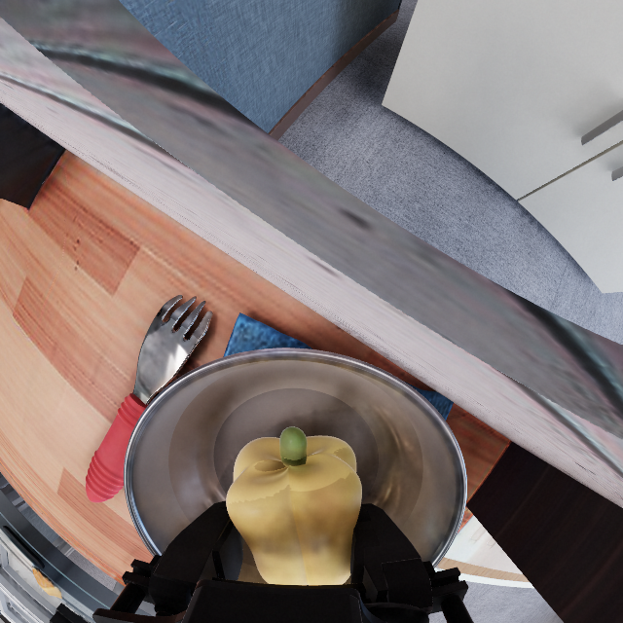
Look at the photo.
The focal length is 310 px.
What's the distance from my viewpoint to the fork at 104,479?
11.9 cm.
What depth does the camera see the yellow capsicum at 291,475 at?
8.1 cm.
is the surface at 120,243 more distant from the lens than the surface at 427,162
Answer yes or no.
No
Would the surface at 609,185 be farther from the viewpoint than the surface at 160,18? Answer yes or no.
Yes
